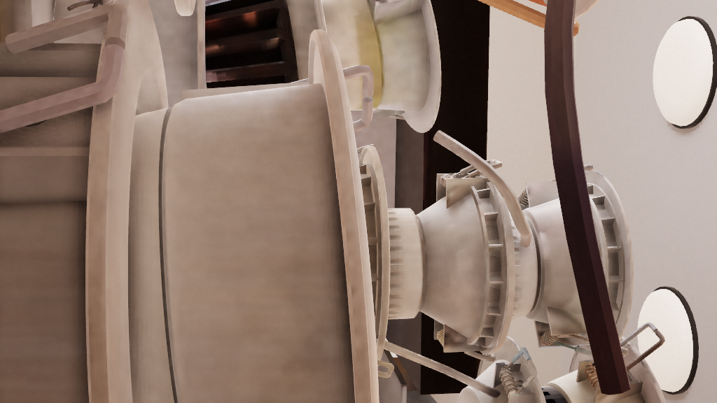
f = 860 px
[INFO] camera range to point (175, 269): 5in
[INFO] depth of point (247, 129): 5in
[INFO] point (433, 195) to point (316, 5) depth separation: 10in
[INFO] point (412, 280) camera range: 15in
